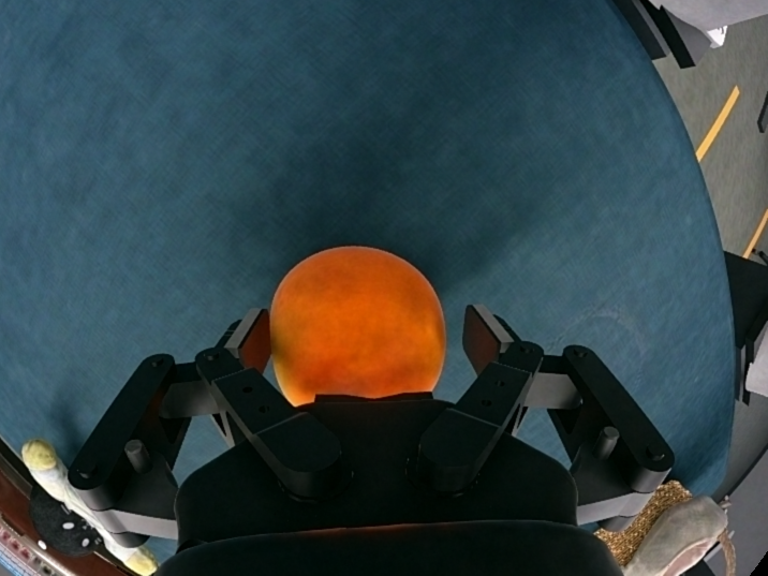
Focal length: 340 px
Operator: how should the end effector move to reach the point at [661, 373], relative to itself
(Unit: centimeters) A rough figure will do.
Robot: Right 26 cm, then down 8 cm, then forward 4 cm
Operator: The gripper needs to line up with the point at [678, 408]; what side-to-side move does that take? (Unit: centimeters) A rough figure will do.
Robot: Right 33 cm
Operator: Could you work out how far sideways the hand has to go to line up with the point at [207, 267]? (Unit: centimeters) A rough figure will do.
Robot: Left 9 cm
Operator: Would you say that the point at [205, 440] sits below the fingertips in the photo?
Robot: Yes
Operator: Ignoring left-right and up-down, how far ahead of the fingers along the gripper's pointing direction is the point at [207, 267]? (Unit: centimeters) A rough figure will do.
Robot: 3 cm
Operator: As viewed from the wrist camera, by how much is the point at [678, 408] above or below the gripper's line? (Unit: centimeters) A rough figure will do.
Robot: Down 14 cm
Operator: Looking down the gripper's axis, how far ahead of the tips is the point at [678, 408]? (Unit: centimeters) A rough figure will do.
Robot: 4 cm
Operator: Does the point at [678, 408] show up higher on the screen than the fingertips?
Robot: No
